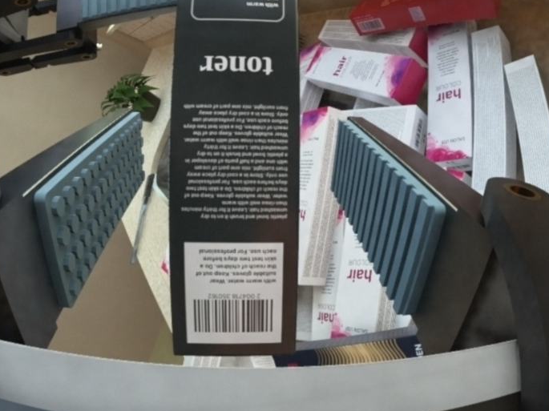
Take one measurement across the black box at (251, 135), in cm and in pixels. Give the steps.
Actual size: about 4.0 cm
Edge pixels: (169, 135), (300, 135)
Apparent size = 300 - 169 = 131 px
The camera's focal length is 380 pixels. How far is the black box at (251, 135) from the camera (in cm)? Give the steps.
Depth = focal length * actual size / apparent size = 380 * 4.0 / 131 = 11.6 cm
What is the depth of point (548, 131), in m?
0.223
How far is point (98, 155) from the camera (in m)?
0.073
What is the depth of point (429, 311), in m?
0.056
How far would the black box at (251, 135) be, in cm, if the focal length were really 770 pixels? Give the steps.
Depth = focal length * actual size / apparent size = 770 * 4.0 / 131 = 23.5 cm
